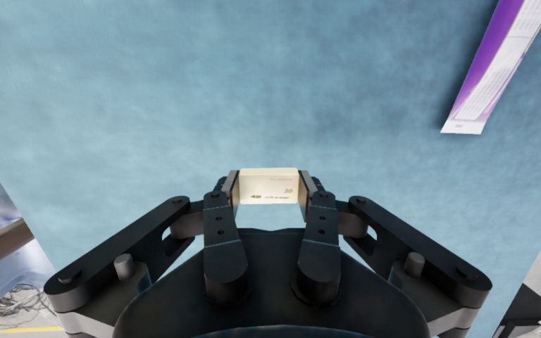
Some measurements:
In a straight line, how far is the purple toothpaste tube at pixel (491, 59) from the fingertips? around 0.223 m
